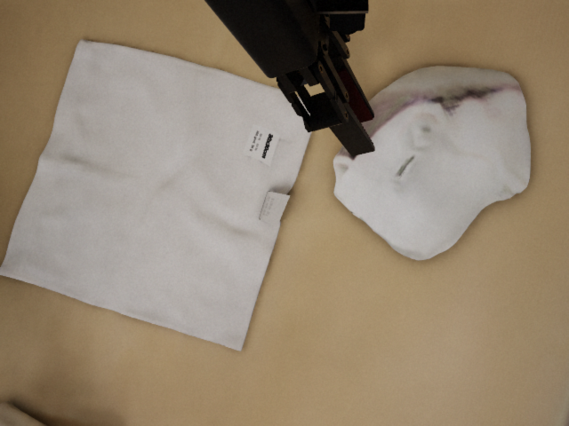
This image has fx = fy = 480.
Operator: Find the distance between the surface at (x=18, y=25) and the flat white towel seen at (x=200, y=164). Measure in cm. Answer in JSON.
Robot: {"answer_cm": 29.2}
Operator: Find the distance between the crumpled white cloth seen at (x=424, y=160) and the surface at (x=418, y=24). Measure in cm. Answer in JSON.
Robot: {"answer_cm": 16.4}
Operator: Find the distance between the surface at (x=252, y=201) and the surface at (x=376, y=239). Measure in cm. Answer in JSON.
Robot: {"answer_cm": 14.8}
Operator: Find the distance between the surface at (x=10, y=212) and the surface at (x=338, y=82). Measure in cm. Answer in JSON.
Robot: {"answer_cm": 44.8}
